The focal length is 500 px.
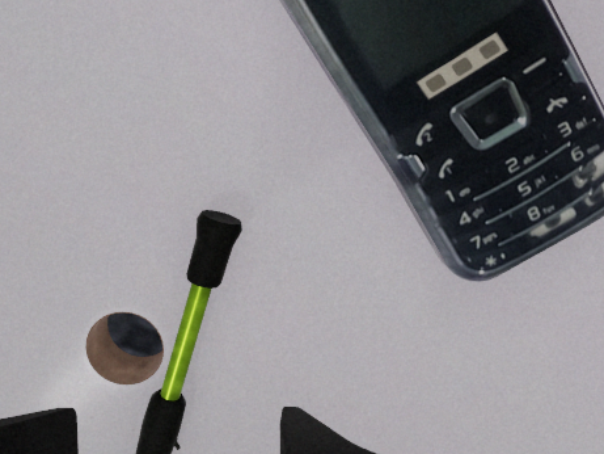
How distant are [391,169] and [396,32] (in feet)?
0.11

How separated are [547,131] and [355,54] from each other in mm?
50

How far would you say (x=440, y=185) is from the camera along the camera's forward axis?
4.94 inches

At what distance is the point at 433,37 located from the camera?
4.68 inches

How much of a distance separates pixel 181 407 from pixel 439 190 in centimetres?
9.4

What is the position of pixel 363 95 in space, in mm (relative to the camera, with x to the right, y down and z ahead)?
(15, -32, 122)

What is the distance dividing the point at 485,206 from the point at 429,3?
5.1 centimetres

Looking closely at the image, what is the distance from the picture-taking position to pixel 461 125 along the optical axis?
4.82 inches

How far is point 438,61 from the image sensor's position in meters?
0.12

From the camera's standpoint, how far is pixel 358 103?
4.84 inches

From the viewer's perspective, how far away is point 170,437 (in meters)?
0.15

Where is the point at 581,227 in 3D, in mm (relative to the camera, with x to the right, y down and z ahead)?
(72, 0, 131)

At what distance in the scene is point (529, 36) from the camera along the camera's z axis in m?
0.12

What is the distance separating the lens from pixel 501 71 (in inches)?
4.74
